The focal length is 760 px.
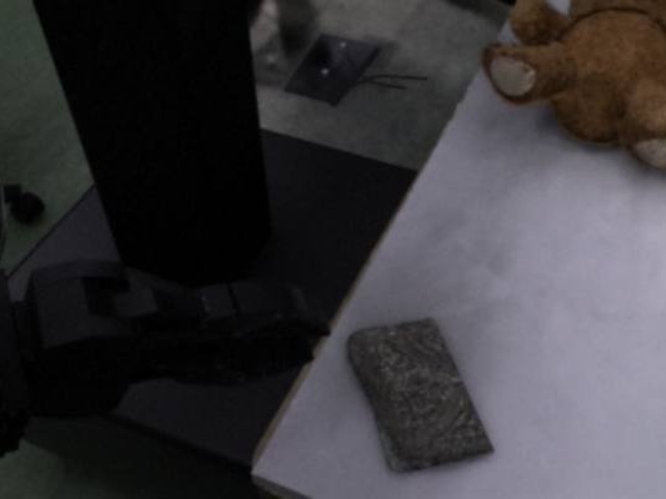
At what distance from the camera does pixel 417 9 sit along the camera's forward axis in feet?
7.114

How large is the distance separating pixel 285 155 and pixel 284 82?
0.728 meters

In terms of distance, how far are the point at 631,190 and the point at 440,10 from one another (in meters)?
1.523

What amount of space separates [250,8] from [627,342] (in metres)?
1.783

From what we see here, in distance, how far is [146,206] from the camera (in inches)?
38.61

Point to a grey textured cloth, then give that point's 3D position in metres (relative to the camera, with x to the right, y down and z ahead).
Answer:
[402, 404], at (0.055, 0.122, 0.597)

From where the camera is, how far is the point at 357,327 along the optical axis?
26.10 inches

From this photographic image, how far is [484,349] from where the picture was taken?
645 millimetres

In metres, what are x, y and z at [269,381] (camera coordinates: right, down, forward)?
(-0.081, 0.168, 0.975)

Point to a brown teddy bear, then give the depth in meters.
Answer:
(622, 86), 0.760 meters

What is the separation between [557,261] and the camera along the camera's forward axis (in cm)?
71.0

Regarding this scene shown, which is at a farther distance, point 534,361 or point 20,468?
point 20,468

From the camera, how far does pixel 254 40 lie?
2.070m

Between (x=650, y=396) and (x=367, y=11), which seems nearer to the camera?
(x=650, y=396)

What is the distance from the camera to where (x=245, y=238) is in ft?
3.481

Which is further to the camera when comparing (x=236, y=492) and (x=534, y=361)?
(x=236, y=492)

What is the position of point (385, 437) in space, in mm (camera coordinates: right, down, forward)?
(41, 145, 588)

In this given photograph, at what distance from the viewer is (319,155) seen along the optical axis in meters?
1.264

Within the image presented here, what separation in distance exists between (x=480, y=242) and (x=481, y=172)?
0.327 feet
